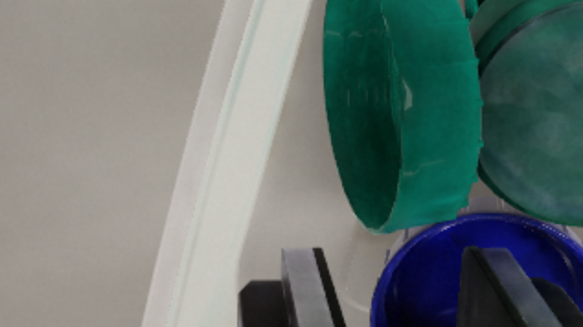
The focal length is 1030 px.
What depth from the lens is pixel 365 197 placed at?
6.48 inches

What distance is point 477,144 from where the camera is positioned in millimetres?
138

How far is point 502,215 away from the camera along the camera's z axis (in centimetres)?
16.5

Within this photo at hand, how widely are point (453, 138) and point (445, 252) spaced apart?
0.048 metres

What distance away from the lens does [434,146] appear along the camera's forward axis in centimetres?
13.6

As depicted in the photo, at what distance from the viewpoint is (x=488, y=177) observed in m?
0.152

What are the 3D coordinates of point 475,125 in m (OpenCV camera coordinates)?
(0.024, -0.005, 0.137)

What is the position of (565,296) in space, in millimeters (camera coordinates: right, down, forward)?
(41, 20, 157)

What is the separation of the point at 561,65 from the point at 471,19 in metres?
0.020

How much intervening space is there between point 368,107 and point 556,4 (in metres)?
0.043

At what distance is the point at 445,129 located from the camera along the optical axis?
13.6 cm

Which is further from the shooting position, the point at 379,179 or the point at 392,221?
the point at 379,179

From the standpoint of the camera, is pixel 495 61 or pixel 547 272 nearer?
pixel 495 61

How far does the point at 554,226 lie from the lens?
16.6 cm

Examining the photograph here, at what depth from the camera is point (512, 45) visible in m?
0.140

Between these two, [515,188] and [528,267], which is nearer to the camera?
[515,188]

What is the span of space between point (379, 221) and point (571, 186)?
0.093ft
